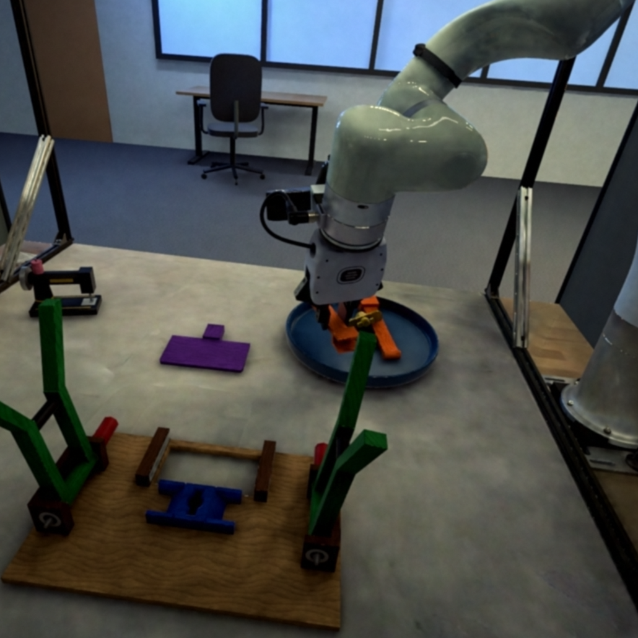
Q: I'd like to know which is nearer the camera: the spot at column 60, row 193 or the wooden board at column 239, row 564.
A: The wooden board at column 239, row 564
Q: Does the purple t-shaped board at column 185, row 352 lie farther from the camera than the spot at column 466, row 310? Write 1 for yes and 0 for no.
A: 0
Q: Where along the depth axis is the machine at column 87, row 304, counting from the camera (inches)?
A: 30 inches
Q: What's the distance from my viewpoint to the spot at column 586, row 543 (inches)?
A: 20 inches
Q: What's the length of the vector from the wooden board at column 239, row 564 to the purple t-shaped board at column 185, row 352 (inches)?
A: 14 inches
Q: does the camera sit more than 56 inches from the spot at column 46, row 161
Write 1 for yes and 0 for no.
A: 0
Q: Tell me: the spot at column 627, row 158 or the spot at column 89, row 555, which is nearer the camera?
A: The spot at column 89, row 555
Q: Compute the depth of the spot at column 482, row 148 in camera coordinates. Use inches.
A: 18 inches
